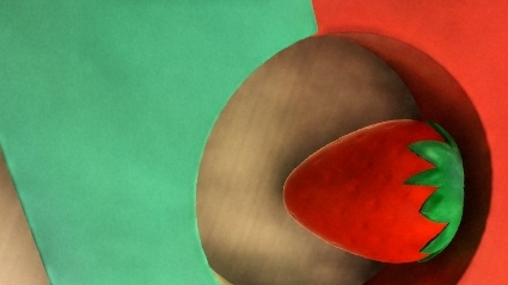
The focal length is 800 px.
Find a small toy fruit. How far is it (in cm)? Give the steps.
Pixel: (359, 196)
Edges: (283, 191), (463, 191)
Apparent size = 463 − 283 = 180 px
Physical size ≈ 4.7 cm
Depth = focal length × physical size ÷ apparent size = 800 × 4.7 ÷ 180 = 20.9 cm
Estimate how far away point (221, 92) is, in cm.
18.0
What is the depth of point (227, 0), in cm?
17.6
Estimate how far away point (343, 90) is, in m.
0.23
